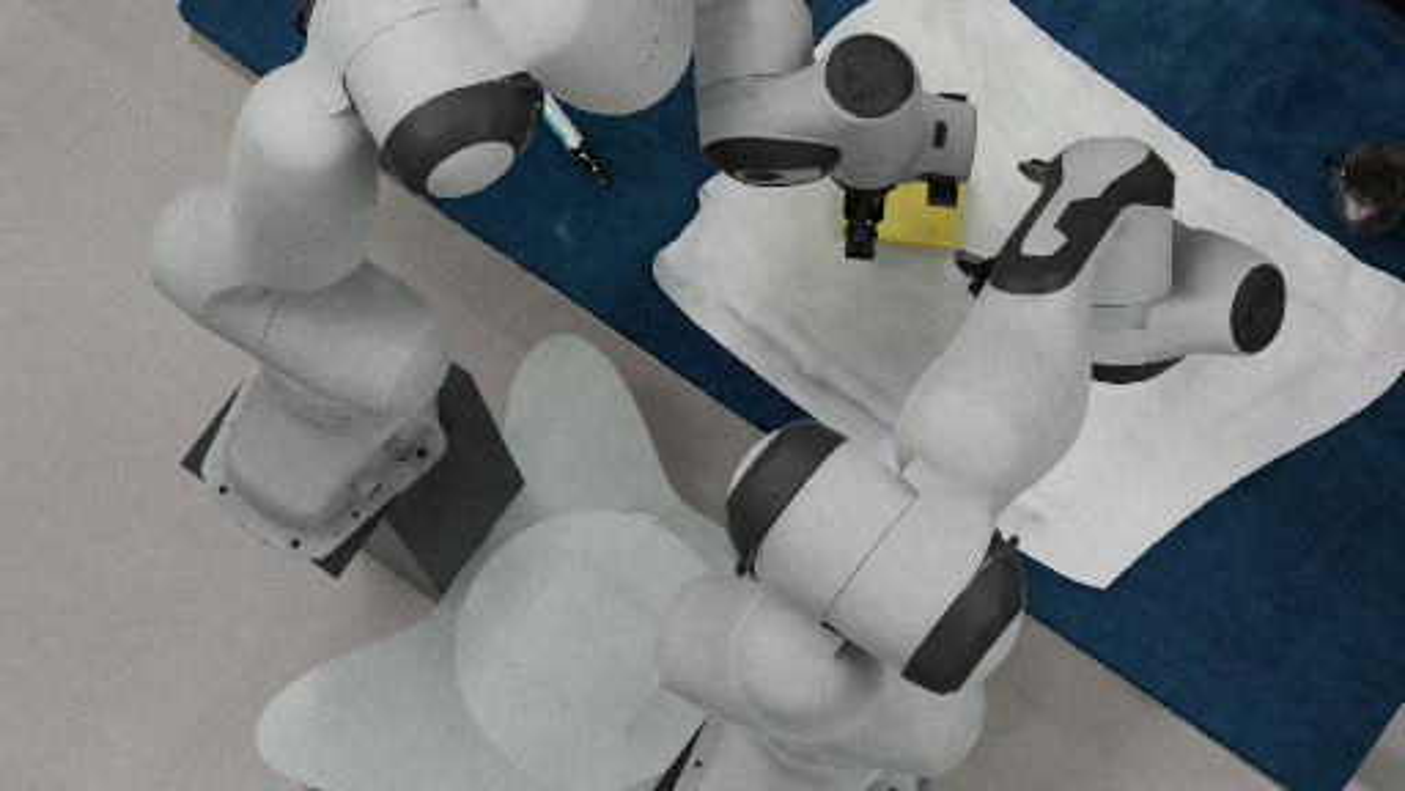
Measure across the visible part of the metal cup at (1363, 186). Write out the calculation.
Real size ≈ 8.0 cm
Edge pixels: (1363, 142), (1363, 235)
Apparent size = 235 − 142 = 93 px
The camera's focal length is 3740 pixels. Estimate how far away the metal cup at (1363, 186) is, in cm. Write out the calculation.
Distance from the camera = focal length × real size / apparent size = 3740 × 8.0 / 93 = 321.7 cm
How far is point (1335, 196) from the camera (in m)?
3.21
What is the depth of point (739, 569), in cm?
254.8
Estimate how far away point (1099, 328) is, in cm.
278.8
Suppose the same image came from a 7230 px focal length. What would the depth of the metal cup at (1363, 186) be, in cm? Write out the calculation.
Distance from the camera = focal length × real size / apparent size = 7230 × 8.0 / 93 = 621.9 cm
